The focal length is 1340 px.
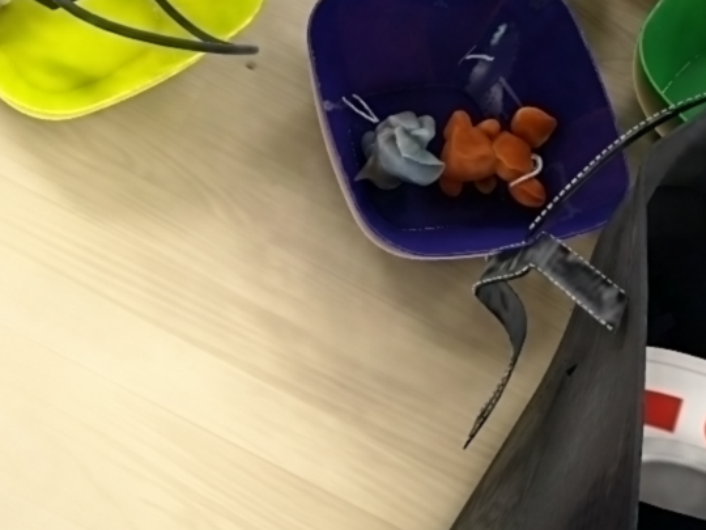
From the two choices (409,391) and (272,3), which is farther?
(272,3)

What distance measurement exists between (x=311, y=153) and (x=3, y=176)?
20.2 cm

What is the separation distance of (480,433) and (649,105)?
253mm

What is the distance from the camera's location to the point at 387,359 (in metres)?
0.851

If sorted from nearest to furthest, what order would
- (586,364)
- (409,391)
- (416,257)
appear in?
(586,364) < (416,257) < (409,391)

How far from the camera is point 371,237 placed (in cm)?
79.8

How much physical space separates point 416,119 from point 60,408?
11.65 inches

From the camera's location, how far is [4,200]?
0.813 metres

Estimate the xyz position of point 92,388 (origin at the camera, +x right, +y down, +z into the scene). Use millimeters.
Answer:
(-154, 72, 789)

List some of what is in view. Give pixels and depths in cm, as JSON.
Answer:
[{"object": "grey plush toy", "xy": [396, 139], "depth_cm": 84.8}, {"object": "orange-brown plush toy", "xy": [489, 144], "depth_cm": 87.8}]

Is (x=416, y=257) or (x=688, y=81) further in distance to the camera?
(x=688, y=81)

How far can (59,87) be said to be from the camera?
2.769ft

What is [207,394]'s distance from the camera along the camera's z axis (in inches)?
31.82

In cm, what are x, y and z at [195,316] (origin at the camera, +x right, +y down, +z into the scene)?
(-9.7, 3.1, 82.3)

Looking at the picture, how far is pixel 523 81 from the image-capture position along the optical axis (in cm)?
91.9

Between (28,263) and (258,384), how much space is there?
157 mm

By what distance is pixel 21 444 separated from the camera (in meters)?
0.766

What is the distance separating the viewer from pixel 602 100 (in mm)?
873
